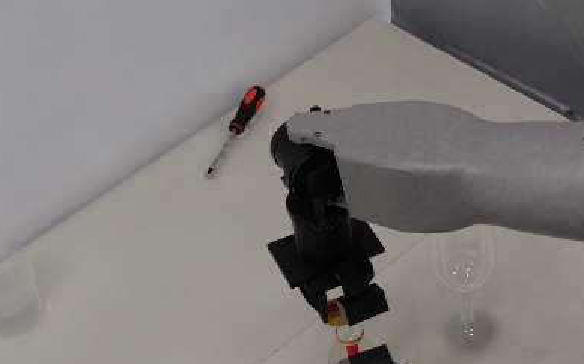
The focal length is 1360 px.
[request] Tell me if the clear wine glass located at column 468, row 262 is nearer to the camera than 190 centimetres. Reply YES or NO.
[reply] YES
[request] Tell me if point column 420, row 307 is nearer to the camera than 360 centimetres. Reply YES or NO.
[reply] YES
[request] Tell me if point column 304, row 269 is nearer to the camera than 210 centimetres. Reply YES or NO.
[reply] YES
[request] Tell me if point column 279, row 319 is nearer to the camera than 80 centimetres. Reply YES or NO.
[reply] NO
